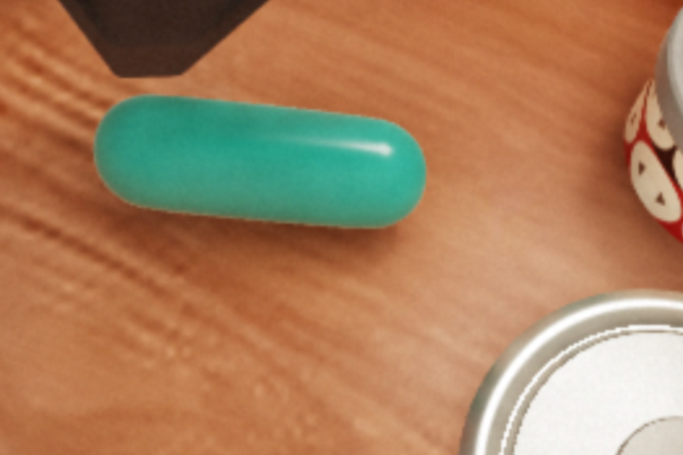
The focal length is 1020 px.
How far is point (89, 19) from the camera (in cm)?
15.6
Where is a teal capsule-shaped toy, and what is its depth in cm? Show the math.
Position in the image: (284, 165)
Endpoints: (93, 145), (425, 179)
Apparent size = sqrt((425 - 93)**2 + (179 - 145)**2) = 334 px
Real size ~ 7.0 cm
Distance from the camera = focal length * real size / apparent size = 1020 * 7.0 / 334 = 21.4 cm
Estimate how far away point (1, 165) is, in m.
0.23
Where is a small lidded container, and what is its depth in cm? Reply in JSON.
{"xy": [668, 191], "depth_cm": 24.6}
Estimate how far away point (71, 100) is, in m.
0.24
